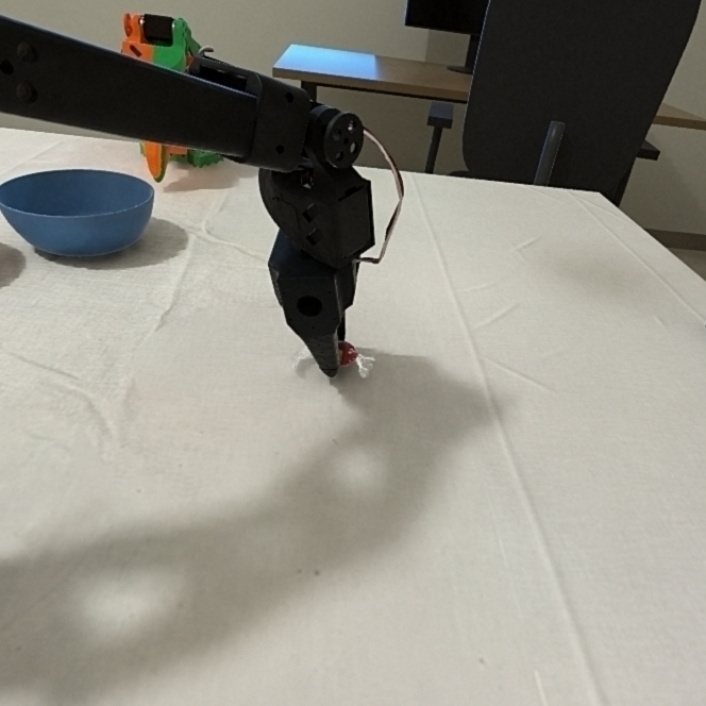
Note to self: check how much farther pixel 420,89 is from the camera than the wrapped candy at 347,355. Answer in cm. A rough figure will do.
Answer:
roughly 138 cm
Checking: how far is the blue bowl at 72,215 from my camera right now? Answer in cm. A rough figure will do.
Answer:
roughly 54 cm
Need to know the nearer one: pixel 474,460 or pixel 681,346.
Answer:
pixel 474,460
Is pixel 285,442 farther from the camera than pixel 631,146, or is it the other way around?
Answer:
pixel 631,146
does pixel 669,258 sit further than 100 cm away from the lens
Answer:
no
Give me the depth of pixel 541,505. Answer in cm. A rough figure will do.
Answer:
roughly 29 cm
